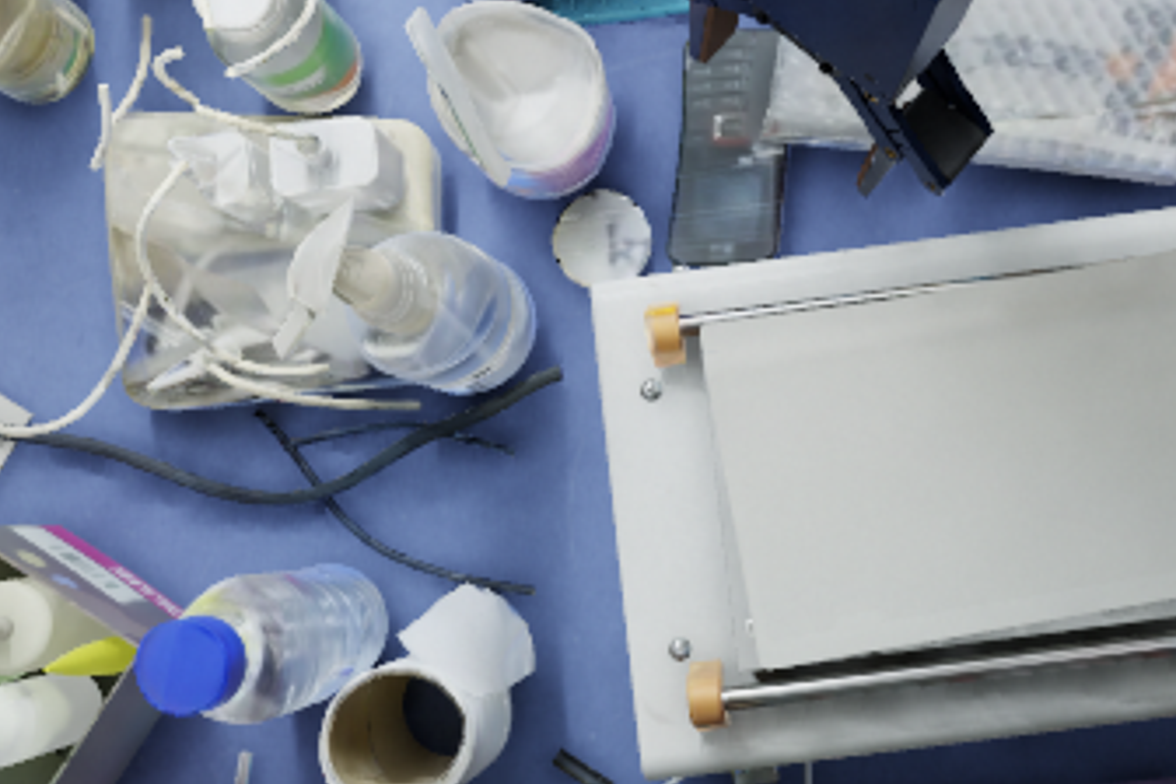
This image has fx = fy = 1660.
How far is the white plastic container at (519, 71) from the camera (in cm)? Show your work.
Physical span ≈ 9.0 cm
Edge pixels: (488, 0), (556, 195)
Apparent span = √((556 − 488)² + (195 − 0)²) = 207 px
Depth = focal length × physical span / apparent span = 1660 × 9.0 / 207 = 72.2 cm
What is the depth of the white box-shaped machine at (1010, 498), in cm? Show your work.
Physical span ≈ 17.8 cm
Edge pixels: (979, 234), (1039, 731)
Apparent span = √((1039 − 979)² + (731 − 234)²) = 501 px
Depth = focal length × physical span / apparent span = 1660 × 17.8 / 501 = 59.0 cm
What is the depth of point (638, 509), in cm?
60.1
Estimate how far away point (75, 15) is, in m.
0.722
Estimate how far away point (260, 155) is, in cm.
67.5
